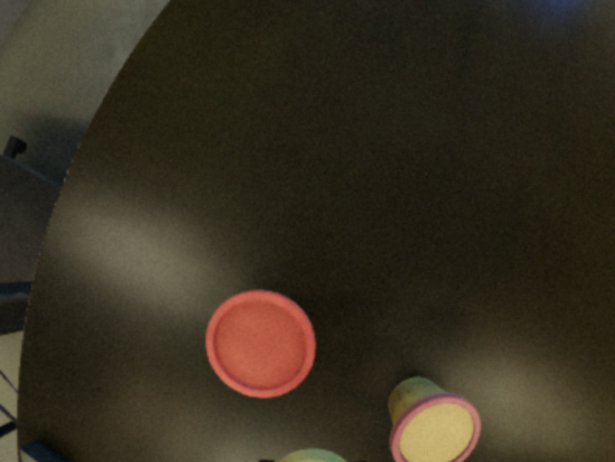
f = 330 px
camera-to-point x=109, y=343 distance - 208 millimeters.
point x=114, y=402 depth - 203 millimeters.
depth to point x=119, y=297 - 211 millimeters.
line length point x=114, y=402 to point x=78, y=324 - 68 millimeters.
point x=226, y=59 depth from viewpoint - 227 millimeters.
